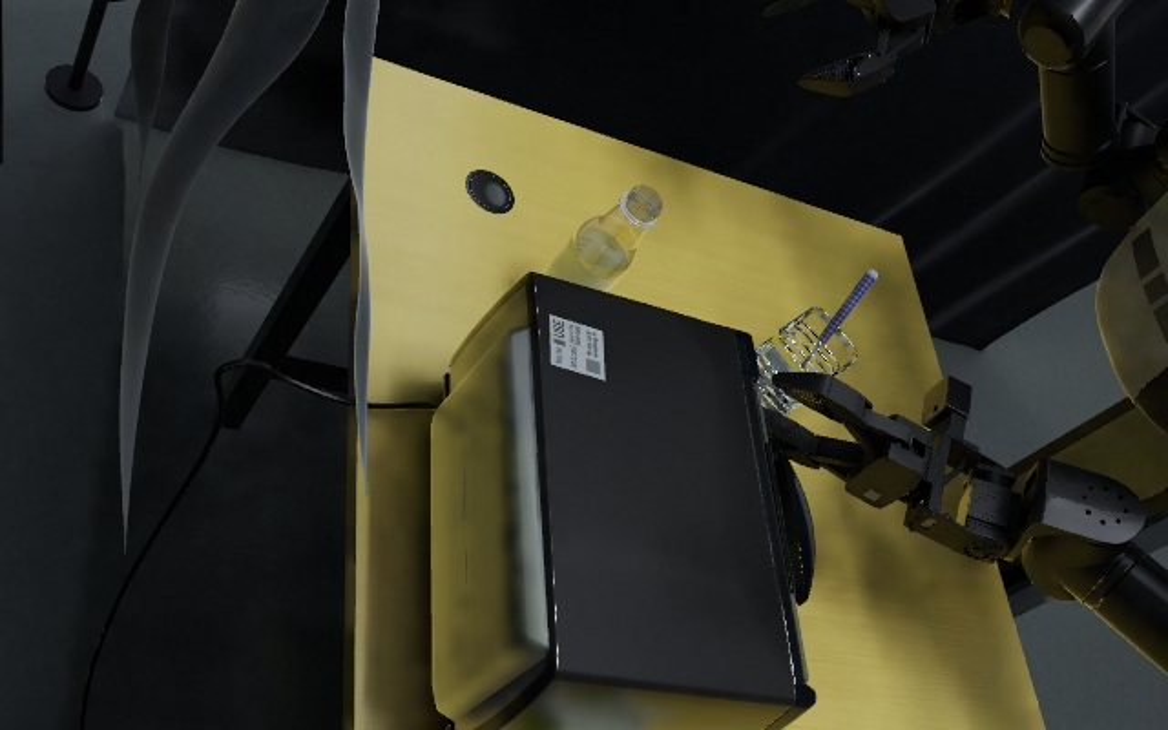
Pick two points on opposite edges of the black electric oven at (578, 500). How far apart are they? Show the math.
Real size ≈ 31.5 cm
Edges: (430, 500), (806, 500)
Apparent size = 806 - 430 = 376 px
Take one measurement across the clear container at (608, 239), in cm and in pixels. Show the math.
Real size ≈ 6.0 cm
Edges: (586, 221), (633, 260)
Apparent size = sqrt((633 - 586)^2 + (260 - 221)^2) = 61 px
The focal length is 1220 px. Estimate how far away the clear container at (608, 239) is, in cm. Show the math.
Depth = focal length * real size / apparent size = 1220 * 6.0 / 61 = 120.0 cm
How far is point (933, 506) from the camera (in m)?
1.162
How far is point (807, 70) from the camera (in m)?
2.066
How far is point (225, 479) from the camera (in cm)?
178.0
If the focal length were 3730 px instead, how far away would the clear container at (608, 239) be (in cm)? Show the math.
Depth = focal length * real size / apparent size = 3730 * 6.0 / 61 = 366.9 cm
